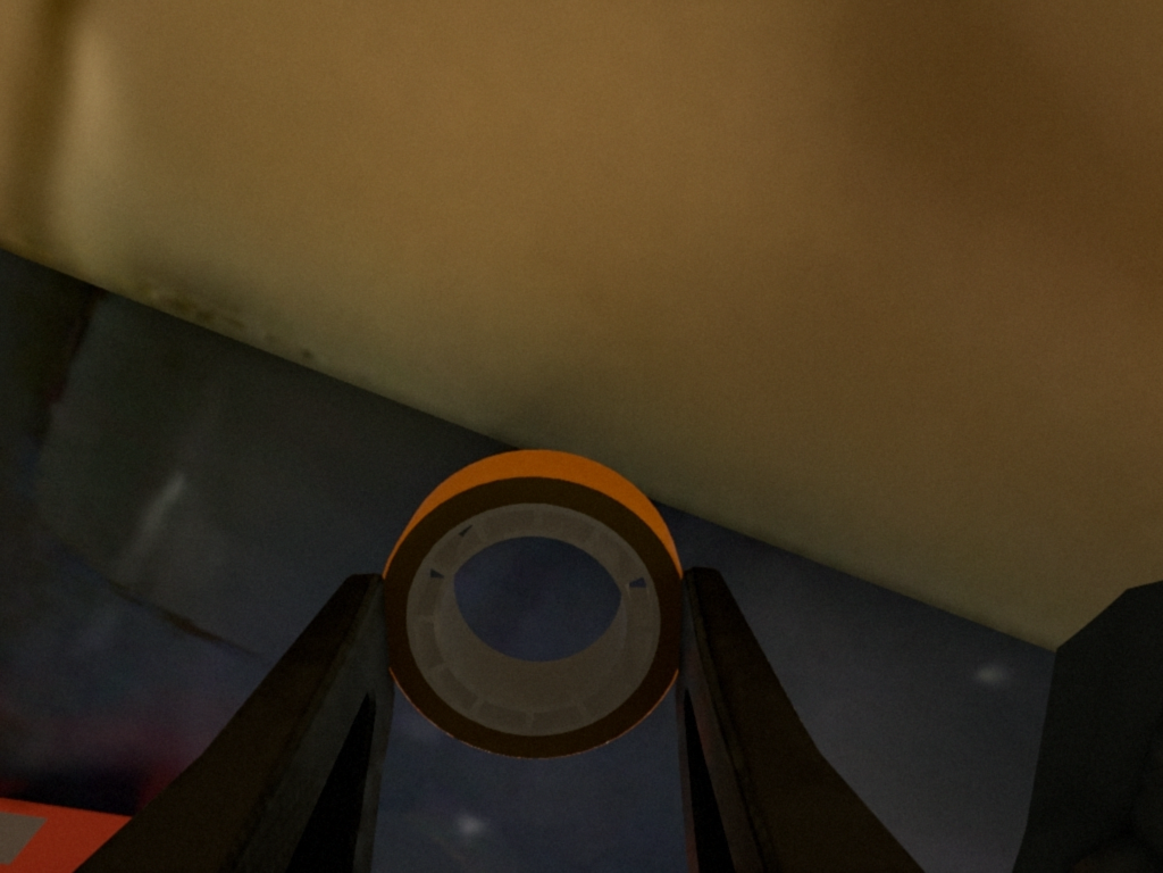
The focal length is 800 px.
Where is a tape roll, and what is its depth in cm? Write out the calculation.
Pixel: (618, 693)
Edges: (532, 450), (532, 758)
Apparent size = 758 - 450 = 308 px
Actual size ~ 4.4 cm
Distance from the camera = focal length * actual size / apparent size = 800 * 4.4 / 308 = 11.4 cm
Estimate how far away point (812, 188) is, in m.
0.12
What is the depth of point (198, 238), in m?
0.12
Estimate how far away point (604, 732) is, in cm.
11.2
